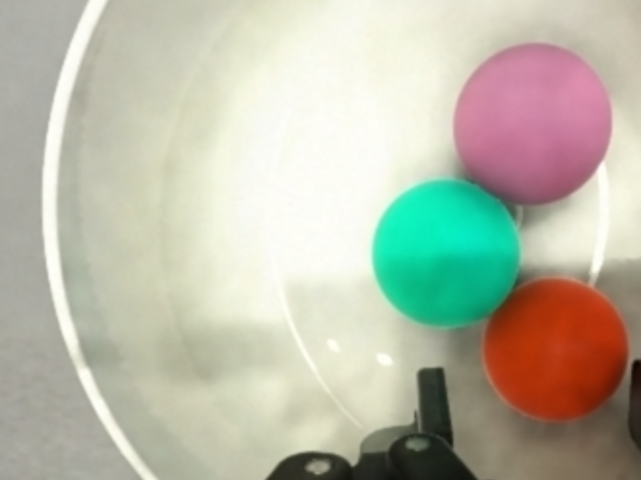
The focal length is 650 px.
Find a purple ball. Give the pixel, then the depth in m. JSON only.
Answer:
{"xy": [519, 140], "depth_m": 0.145}

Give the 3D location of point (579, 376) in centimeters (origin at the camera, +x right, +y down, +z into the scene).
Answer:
(6.3, 3.3, 15.0)

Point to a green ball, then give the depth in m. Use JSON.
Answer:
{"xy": [461, 242], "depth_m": 0.154}

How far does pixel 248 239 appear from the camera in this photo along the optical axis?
0.185 m

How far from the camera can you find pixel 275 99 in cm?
17.7

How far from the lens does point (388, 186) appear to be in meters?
0.191

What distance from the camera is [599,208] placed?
18.2 cm

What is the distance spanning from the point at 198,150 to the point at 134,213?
24mm

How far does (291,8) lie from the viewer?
164 millimetres

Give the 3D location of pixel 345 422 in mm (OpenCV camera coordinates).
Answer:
(7, 53, 188)

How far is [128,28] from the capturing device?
134 mm

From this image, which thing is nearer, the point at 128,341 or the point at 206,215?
the point at 128,341

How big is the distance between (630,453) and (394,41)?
0.426ft

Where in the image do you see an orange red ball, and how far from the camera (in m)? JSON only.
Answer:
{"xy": [533, 366], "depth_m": 0.154}

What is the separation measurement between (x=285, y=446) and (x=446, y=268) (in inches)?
2.63

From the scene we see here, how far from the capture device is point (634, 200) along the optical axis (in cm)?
17.7

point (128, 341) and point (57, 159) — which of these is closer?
point (57, 159)

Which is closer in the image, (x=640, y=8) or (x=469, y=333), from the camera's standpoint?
(x=640, y=8)

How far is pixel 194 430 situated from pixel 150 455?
0.015 m

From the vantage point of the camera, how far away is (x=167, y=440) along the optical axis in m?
0.152
